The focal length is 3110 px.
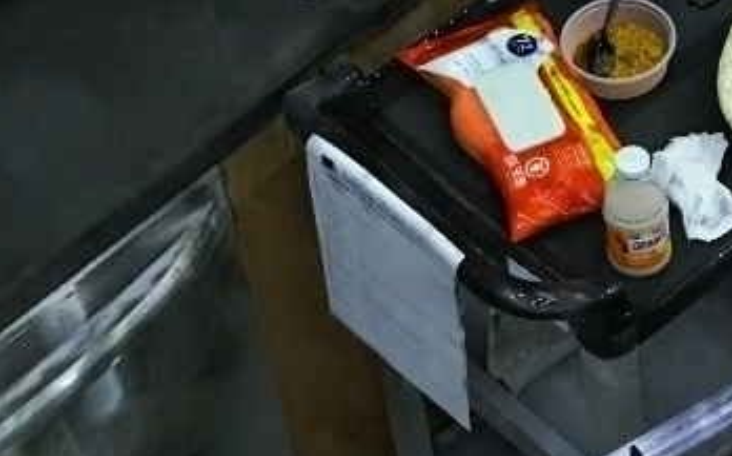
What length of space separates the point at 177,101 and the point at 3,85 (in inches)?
7.47

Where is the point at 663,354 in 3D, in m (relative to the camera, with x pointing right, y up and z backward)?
(0.322, -0.137, -3.371)

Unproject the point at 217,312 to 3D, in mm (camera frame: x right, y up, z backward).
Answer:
(-157, -89, -3295)

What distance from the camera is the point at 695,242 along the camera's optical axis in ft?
9.96

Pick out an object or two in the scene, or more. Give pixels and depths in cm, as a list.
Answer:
- paper sheet [367,255]: 306.9 cm

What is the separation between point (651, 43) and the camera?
3.20m

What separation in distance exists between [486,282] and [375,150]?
1.052ft

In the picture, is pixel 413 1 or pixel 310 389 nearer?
pixel 413 1

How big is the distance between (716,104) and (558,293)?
0.35 metres

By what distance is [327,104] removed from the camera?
3.11 meters

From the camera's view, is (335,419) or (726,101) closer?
(726,101)

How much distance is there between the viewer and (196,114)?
3173 millimetres

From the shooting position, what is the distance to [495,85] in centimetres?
313.2

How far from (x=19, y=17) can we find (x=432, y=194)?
19.73 inches

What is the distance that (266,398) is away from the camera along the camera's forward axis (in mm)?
3454

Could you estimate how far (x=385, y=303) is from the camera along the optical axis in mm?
3100

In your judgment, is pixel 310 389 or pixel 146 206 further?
pixel 310 389

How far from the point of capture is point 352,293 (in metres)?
3.15
